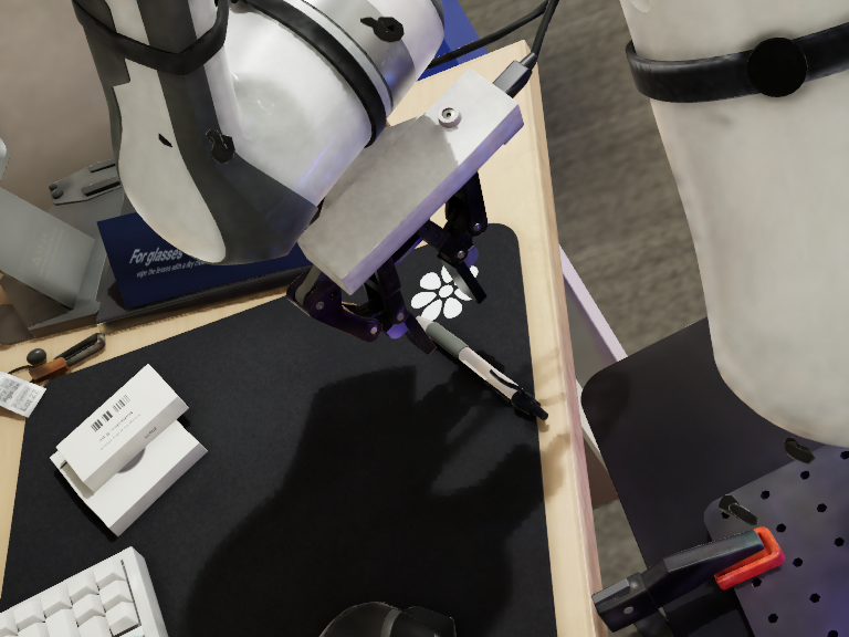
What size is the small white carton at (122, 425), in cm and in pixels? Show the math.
True span ≈ 8.7 cm
Endpoints: (74, 470), (168, 385)
Apparent span = √((168 - 74)² + (470 - 385)²) = 127 px
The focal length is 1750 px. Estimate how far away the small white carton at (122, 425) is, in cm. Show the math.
Depth = focal length × true span / apparent span = 1750 × 8.7 / 127 = 119.9 cm
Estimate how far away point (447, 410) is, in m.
1.127
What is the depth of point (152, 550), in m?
1.168
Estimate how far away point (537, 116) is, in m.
1.286
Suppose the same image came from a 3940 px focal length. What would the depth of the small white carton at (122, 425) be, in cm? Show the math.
Depth = focal length × true span / apparent span = 3940 × 8.7 / 127 = 269.9 cm
